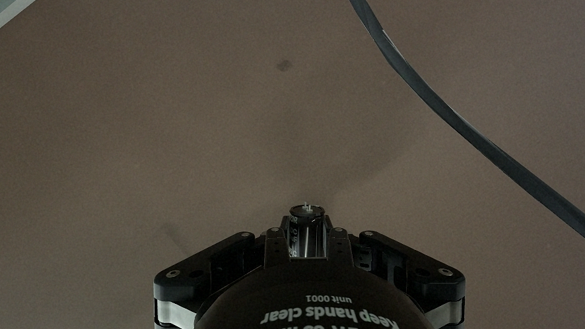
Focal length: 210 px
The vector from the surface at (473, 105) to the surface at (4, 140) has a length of 0.49 meters.
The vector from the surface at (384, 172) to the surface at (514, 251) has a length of 0.16 meters.
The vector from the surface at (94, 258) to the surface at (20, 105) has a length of 0.18 meters.
